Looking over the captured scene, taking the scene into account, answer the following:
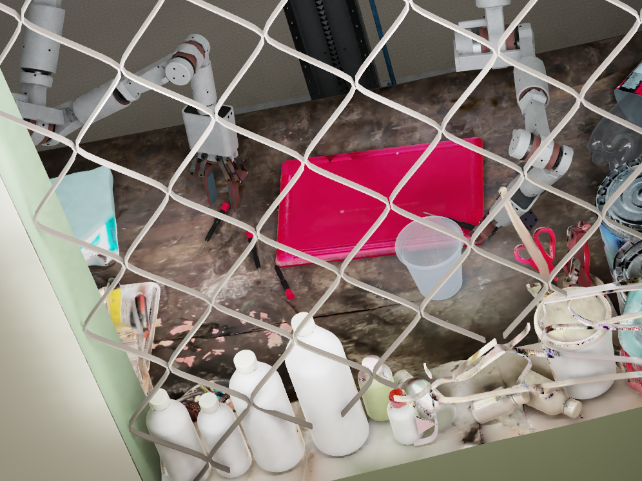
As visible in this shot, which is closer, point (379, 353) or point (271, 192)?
point (379, 353)

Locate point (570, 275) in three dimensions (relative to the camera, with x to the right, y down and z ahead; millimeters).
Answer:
(372, 53, 3489)

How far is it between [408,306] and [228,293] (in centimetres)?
85.4

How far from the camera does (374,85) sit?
4.637 m

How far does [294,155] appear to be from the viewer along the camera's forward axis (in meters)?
2.982

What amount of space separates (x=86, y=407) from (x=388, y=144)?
1101mm

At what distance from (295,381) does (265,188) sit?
0.872 meters

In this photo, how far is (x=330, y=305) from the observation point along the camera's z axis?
12.989ft

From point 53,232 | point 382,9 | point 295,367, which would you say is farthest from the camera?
point 382,9

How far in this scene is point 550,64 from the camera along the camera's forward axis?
13.816 ft

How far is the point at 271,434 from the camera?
340.1 cm

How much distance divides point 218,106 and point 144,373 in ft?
3.417

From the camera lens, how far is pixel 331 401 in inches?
132.78

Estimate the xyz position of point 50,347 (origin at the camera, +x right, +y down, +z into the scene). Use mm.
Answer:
(-366, 145, 3159)

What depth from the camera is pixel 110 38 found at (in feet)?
18.762

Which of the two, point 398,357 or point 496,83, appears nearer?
point 398,357

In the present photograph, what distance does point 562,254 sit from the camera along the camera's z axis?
3.923 m

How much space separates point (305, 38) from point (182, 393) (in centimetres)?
96.5

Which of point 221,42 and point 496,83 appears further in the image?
point 221,42

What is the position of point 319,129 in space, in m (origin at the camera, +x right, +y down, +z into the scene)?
(-0.003, -0.203, 4.243)

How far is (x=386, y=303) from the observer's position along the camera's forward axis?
3935 mm

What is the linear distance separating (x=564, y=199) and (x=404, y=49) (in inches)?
60.26

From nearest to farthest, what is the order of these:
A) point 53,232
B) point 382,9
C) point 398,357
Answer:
1. point 53,232
2. point 398,357
3. point 382,9
